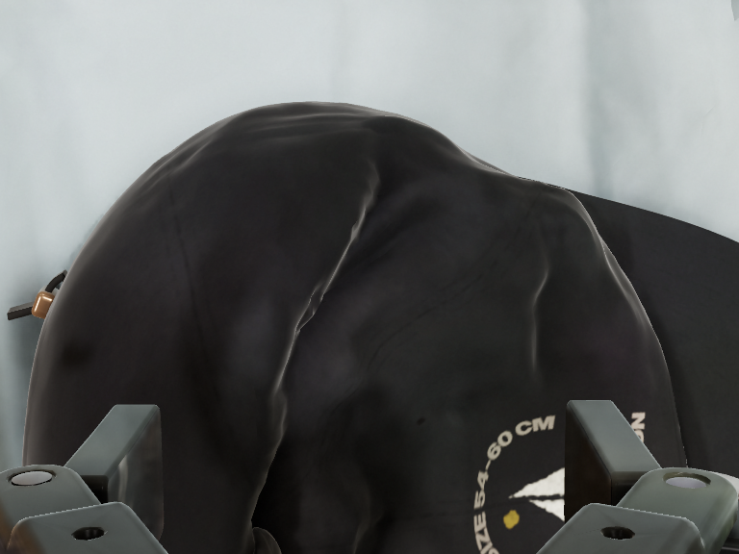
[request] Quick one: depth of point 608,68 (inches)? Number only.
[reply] 14
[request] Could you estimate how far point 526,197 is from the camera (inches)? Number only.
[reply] 12
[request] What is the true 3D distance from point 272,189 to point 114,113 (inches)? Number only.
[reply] 4
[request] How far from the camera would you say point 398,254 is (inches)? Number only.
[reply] 11
